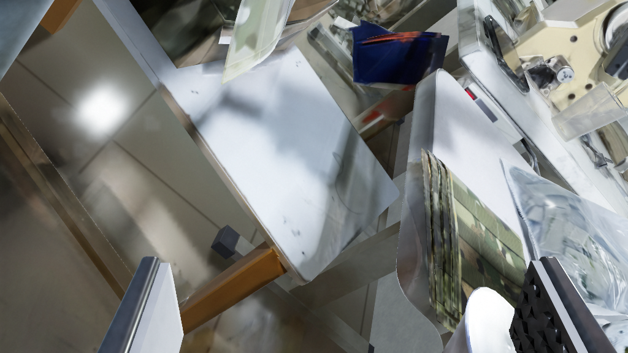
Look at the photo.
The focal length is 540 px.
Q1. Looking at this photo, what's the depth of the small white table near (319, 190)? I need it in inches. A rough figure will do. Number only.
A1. 33

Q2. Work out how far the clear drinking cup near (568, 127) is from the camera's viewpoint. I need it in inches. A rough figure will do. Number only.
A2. 35

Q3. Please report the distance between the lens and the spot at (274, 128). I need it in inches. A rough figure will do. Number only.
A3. 33

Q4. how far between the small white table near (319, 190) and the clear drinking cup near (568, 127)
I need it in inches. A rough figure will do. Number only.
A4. 17

